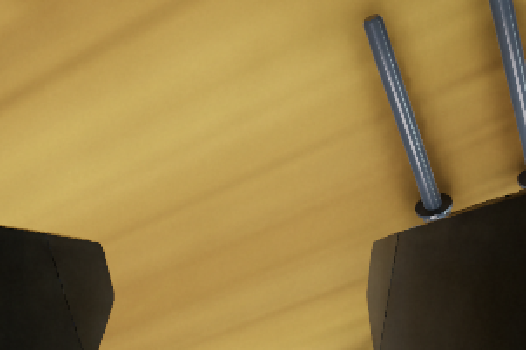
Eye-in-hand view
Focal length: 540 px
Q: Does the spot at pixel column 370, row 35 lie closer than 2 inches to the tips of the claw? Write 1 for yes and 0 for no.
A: 0
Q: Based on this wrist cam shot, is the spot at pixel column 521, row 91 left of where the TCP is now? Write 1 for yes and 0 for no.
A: 0
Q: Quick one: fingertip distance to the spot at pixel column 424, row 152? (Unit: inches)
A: about 2.9 inches
